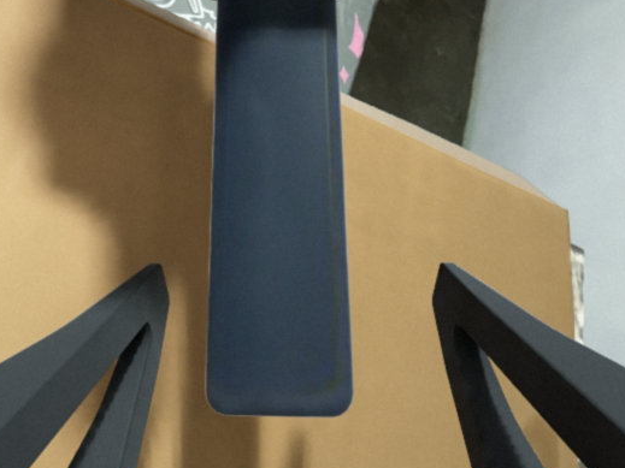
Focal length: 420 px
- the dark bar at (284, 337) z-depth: 11 cm.
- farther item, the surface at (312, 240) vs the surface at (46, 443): The surface at (312, 240).
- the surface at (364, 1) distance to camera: 83 cm.
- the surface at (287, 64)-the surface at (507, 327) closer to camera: The surface at (507, 327).
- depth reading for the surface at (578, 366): 7 cm.
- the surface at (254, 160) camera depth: 11 cm.
